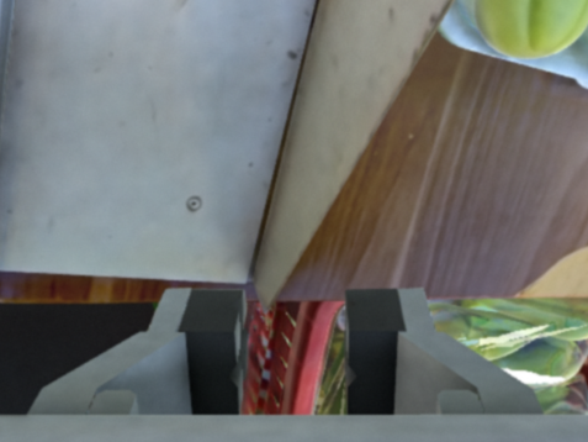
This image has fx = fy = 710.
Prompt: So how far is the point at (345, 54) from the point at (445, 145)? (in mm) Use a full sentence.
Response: Taking depth into account, the point at (345, 54) and the point at (445, 145) are 114mm apart.

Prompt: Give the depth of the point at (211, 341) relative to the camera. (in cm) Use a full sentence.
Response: The point at (211, 341) has a depth from the camera of 11.9cm.

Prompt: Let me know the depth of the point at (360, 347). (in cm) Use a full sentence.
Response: Relative to the camera, the point at (360, 347) sits at a depth of 11.8cm.

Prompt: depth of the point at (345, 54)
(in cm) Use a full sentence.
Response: In this image, the depth of the point at (345, 54) is roughly 31.2cm.

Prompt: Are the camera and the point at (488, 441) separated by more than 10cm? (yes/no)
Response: No

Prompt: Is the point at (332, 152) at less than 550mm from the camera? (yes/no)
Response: Yes

